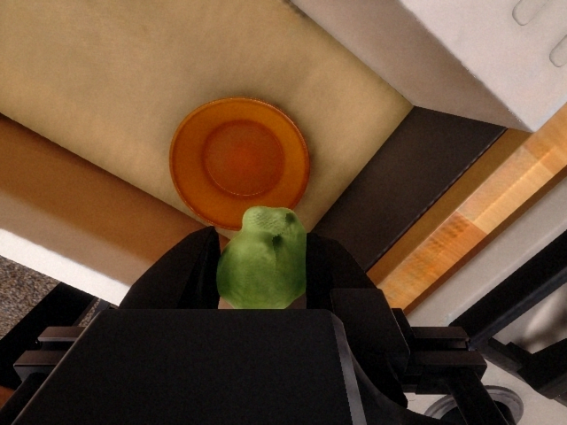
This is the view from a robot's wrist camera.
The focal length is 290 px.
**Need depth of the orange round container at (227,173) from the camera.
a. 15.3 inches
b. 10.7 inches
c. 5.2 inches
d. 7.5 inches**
d.

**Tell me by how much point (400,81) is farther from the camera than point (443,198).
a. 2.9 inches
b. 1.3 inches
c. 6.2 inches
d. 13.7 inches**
b.

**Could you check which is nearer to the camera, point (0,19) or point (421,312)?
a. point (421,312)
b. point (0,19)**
a.

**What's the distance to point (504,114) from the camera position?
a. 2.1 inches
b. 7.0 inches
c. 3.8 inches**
c.

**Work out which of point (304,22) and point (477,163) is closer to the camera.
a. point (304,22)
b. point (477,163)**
b.

